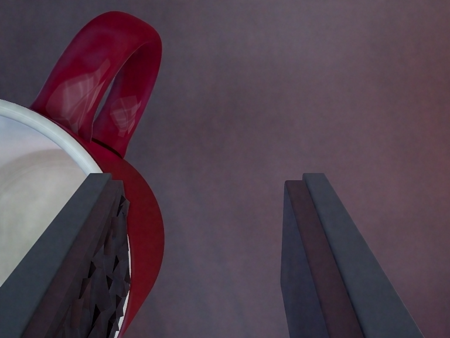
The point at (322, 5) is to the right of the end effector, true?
Yes
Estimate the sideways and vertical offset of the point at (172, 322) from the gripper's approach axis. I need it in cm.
3.1 centimetres to the left; 17.0 centimetres down
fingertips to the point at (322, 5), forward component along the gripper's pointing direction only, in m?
0.244 metres
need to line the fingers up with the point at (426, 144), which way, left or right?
Right
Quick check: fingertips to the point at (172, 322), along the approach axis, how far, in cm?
20.7 centimetres
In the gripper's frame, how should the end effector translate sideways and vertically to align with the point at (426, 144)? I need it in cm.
12.5 centimetres to the right; 5.8 centimetres down
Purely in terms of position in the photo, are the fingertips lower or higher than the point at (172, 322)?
Higher
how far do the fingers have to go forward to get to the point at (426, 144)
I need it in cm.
22.9 centimetres
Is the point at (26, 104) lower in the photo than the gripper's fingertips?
No
